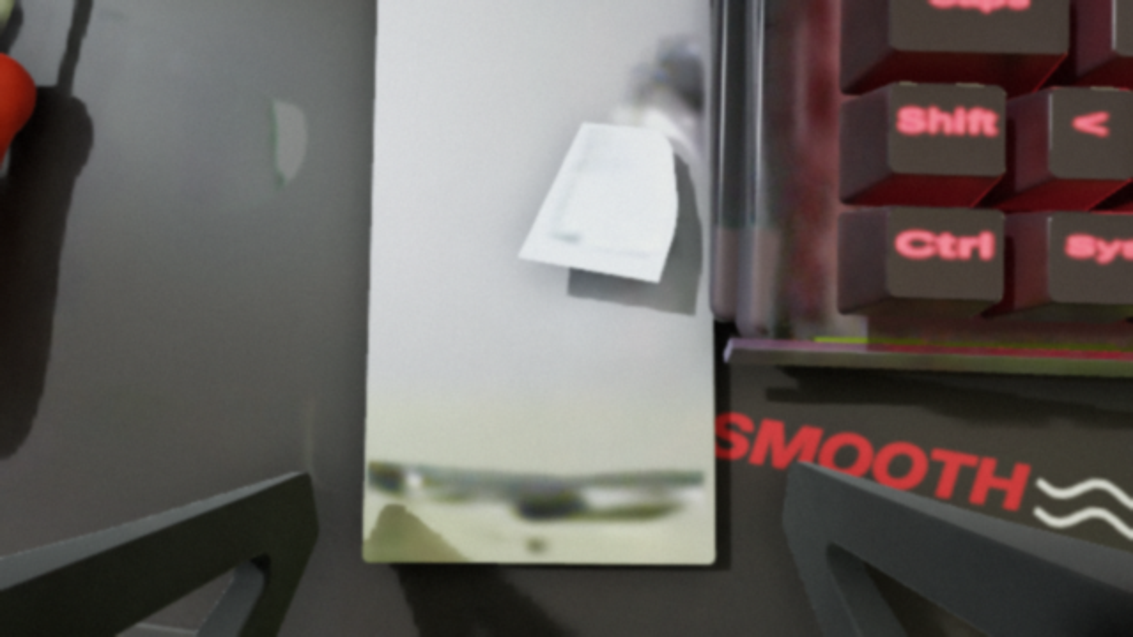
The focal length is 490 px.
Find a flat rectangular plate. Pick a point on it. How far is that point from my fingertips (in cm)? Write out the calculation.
Where the fingertips would meet: at (547, 498), depth ≈ 9.2 cm
Flat rectangular plate: at (558, 409), depth ≈ 10.3 cm
Forward = object depth - fingertip depth = 10.3 - 9.2 = 1.1 cm
Right of the fingertips ≈ 0.2 cm
Down from the fingertips ≈ -1.5 cm
Distance = sqrt(forward^2 + right^2 + down^2) = sqrt(1.1^2 + 0.2^2 + (-1.5)^2) = 1.9 cm
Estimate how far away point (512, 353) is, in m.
0.10
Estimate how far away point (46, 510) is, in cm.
11.0
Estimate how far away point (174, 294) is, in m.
0.11
